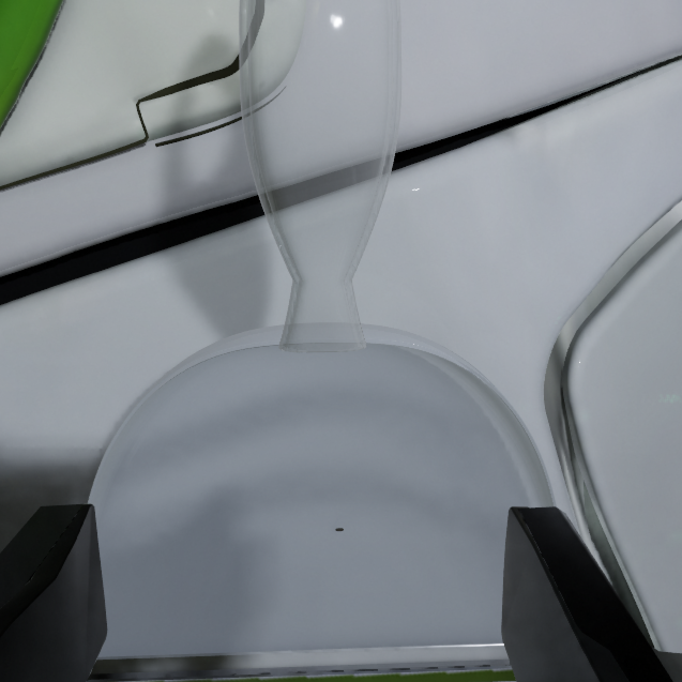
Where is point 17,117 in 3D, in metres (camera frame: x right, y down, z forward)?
(-0.104, -0.072, 0.232)

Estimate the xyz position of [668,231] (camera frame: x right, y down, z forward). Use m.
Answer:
(0.148, -0.049, 0.326)

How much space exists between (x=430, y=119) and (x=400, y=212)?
0.109ft

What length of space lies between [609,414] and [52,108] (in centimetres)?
24.3

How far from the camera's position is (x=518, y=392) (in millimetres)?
284

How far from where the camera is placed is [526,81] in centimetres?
25.9

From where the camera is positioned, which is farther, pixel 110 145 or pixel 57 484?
pixel 57 484

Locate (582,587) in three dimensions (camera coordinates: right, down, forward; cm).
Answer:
(2.6, 2.6, 7.8)

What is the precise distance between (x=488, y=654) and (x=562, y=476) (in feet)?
0.272

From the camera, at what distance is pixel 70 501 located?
0.932 feet

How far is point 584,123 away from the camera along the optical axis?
0.938 ft

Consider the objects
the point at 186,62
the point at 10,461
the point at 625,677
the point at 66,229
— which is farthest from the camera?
the point at 10,461

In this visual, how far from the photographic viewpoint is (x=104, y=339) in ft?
0.875

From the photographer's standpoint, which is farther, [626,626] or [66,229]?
[66,229]

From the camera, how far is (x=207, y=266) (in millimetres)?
261

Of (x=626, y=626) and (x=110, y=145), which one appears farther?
(x=110, y=145)

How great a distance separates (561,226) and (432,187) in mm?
61

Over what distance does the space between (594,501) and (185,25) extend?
0.822ft

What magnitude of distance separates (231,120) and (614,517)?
0.746ft

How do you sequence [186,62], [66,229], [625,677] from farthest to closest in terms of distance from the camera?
[66,229] → [186,62] → [625,677]

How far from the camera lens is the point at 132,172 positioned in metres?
0.245

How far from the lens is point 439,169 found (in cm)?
25.9

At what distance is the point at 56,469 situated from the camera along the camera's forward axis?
0.280m
